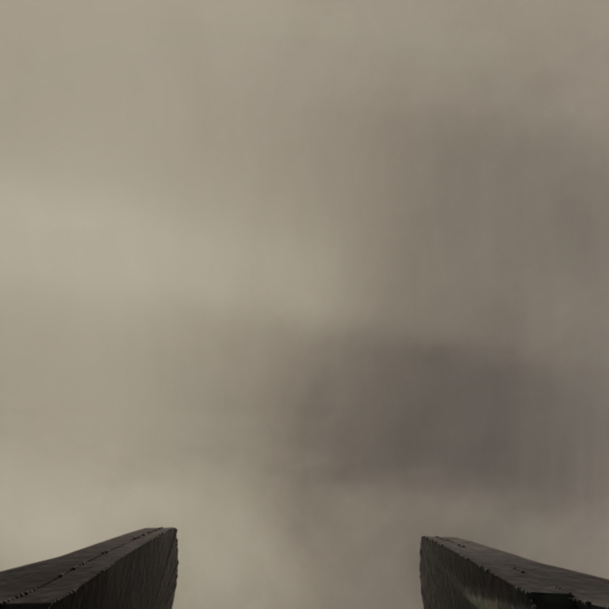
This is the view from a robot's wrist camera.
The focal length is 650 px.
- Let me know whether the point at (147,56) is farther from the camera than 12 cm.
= Yes.
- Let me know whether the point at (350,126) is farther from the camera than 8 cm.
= Yes.
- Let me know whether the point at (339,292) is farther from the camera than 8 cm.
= Yes.
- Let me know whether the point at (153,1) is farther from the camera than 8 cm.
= Yes.
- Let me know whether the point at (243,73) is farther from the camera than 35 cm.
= No.
